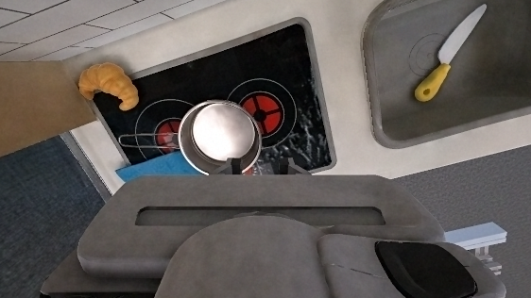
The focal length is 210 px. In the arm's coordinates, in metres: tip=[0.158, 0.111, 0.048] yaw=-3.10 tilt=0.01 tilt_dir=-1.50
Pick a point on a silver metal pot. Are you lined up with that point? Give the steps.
Silver metal pot: pixel (214, 128)
Where the gripper would land: (259, 149)
Offset right in the picture ≈ -0.057 m
Offset up in the picture ≈ 0.016 m
Picture right, in the arm's axes = (cos(yaw), sin(yaw)) = (cos(-3.10), sin(-3.10)) = (-0.999, -0.042)
Picture up, in the arm's axes = (-sin(yaw), cos(yaw)) = (0.042, -0.999)
Move = offset right × picture right + offset up × picture up = -0.057 × (-0.999, -0.042) + 0.016 × (0.042, -0.999) = (0.058, -0.014) m
New position = tip + move = (0.158, 0.111) + (0.058, -0.014) = (0.216, 0.097) m
Length of the move = √(0.058² + (-0.014)²) = 0.060 m
Lined up (within 0.02 m)? 0.060 ≥ 0.02, so no
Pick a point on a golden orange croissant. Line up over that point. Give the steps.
Golden orange croissant: pixel (116, 81)
Where the gripper would land: (259, 149)
Offset right in the picture ≈ -0.157 m
Offset up in the picture ≈ 0.078 m
Picture right, in the arm's axes = (cos(yaw), sin(yaw)) = (cos(-3.10), sin(-3.10)) = (-0.999, -0.042)
Picture up, in the arm's axes = (-sin(yaw), cos(yaw)) = (0.042, -0.999)
Move = offset right × picture right + offset up × picture up = -0.157 × (-0.999, -0.042) + 0.078 × (0.042, -0.999) = (0.160, -0.071) m
New position = tip + move = (0.158, 0.111) + (0.160, -0.071) = (0.318, 0.040) m
Length of the move = √(0.160² + (-0.071)²) = 0.175 m
Lined up before moving (within 0.02 m)? 0.175 ≥ 0.02, so no
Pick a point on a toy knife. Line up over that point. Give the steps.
Toy knife: pixel (459, 32)
Where the gripper would land: (259, 149)
Offset right in the picture ≈ 0.276 m
Offset up in the picture ≈ 0.134 m
Picture right, in the arm's axes = (cos(yaw), sin(yaw)) = (cos(-3.10), sin(-3.10)) = (-0.999, -0.042)
Picture up, in the arm's axes = (-sin(yaw), cos(yaw)) = (0.042, -0.999)
Move = offset right × picture right + offset up × picture up = 0.276 × (-0.999, -0.042) + 0.134 × (0.042, -0.999) = (-0.270, -0.145) m
New position = tip + move = (0.158, 0.111) + (-0.270, -0.145) = (-0.112, -0.034) m
Length of the move = √((-0.270)² + (-0.145)²) = 0.306 m
Lined up before moving (within 0.02 m)? 0.306 ≥ 0.02, so no
